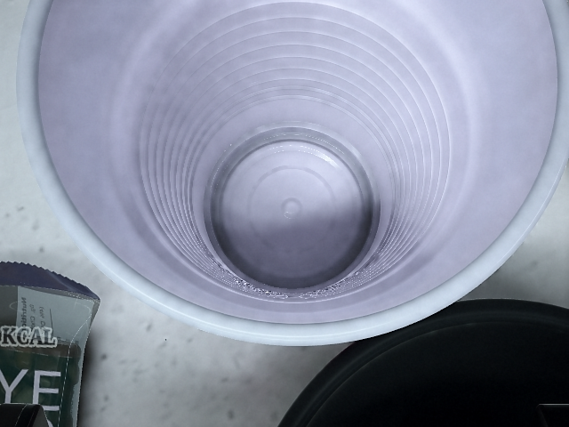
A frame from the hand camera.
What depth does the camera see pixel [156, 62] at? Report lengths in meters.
Pixel [156, 62] appears at a camera distance of 0.149m.

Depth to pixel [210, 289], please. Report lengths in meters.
The depth of pixel [210, 289] is 0.128m.

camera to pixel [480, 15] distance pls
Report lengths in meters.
Relative to the camera, pixel [480, 15] sits at a depth of 0.127m.

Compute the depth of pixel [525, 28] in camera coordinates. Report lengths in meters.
Pixel [525, 28] sits 0.114m from the camera.

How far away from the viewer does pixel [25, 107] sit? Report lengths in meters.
Judging by eye, pixel [25, 107] is 0.102m from the camera.

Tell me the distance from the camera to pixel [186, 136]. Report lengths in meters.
The depth of pixel [186, 136] is 0.182m.

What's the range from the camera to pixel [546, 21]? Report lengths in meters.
The camera sees pixel [546, 21] at a depth of 0.108m.

